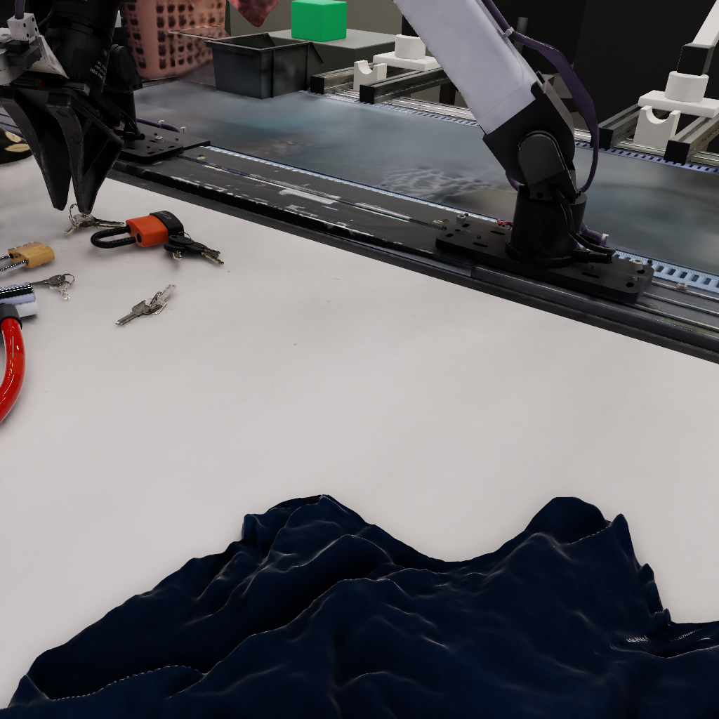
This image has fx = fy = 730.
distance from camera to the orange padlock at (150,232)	27.3in
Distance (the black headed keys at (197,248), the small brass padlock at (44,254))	5.3in
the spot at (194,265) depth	26.5in
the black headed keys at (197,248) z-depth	27.1in
